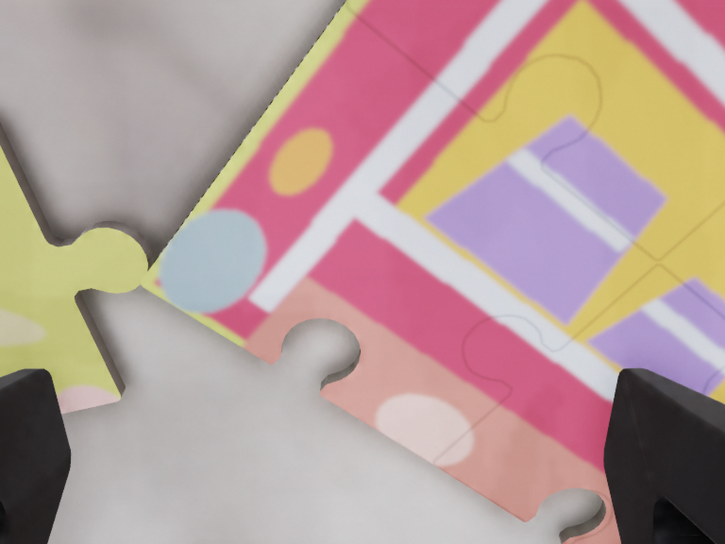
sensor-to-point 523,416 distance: 109 mm.
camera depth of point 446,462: 114 mm.
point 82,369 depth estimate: 107 mm.
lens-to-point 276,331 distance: 103 mm.
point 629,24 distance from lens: 81 mm.
